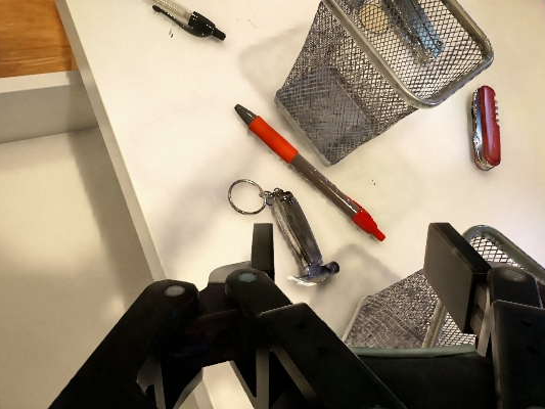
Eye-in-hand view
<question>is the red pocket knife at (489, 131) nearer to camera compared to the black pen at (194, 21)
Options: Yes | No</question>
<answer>No</answer>
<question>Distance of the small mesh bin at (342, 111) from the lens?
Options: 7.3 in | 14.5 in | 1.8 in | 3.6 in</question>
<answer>14.5 in</answer>
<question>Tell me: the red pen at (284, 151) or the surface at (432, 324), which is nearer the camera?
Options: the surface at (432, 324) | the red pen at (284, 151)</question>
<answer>the surface at (432, 324)</answer>
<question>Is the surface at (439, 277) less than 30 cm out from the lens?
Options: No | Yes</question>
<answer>Yes</answer>
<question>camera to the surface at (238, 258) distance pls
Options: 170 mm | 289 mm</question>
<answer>289 mm</answer>
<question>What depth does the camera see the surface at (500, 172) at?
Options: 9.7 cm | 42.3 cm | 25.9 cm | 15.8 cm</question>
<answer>42.3 cm</answer>
